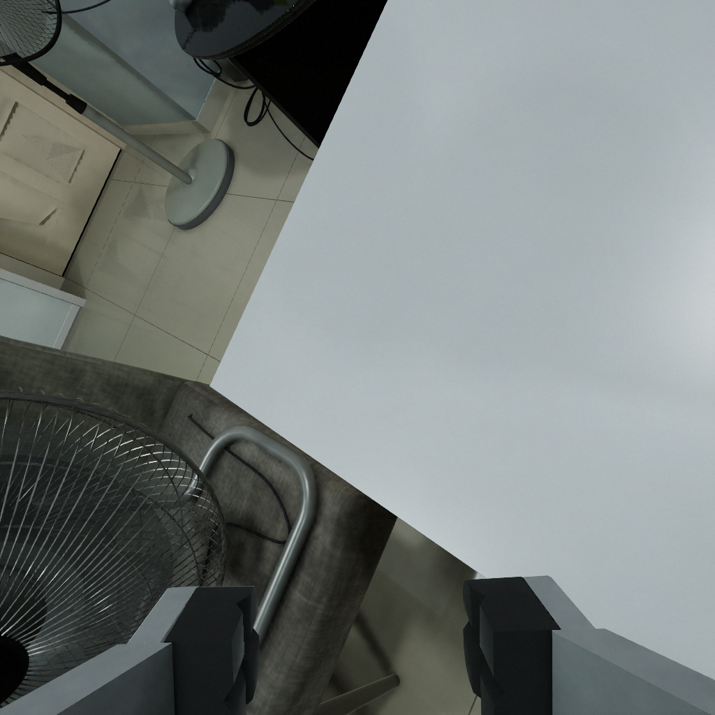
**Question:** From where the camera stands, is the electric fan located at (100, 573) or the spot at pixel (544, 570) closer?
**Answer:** spot at pixel (544, 570)

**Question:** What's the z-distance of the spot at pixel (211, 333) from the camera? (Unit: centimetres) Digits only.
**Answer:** 162

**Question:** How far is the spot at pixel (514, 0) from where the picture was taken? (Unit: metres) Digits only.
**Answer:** 0.27

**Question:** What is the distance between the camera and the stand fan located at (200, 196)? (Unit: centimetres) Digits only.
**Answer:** 184

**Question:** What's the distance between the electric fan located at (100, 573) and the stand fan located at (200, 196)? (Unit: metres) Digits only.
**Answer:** 1.64

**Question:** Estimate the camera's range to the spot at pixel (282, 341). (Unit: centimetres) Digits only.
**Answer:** 30

